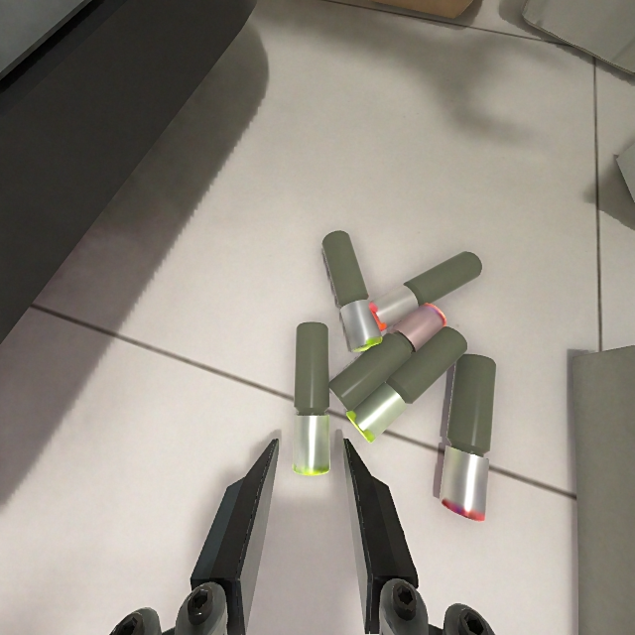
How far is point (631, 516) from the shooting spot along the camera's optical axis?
10.7cm

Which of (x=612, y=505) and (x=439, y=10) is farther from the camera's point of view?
(x=439, y=10)

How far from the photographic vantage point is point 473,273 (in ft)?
0.504

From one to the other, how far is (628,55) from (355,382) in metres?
0.392

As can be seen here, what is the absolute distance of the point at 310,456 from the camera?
0.121 metres

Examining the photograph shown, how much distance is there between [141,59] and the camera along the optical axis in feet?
0.365

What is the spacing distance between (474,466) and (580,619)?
83 mm

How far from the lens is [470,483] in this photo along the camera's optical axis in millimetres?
117

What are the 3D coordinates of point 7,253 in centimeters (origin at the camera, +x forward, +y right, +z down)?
(9.1, -11.4, -2.4)

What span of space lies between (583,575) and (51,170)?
293 millimetres

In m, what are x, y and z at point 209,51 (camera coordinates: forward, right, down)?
(0.144, -0.063, -0.155)

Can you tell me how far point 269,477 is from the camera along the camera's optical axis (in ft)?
0.319

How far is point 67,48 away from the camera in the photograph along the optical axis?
0.089m

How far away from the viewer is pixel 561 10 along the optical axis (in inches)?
9.26

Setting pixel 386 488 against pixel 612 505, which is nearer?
pixel 386 488

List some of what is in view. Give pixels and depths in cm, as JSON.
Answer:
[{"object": "vial", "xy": [317, 431], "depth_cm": 12.5}]
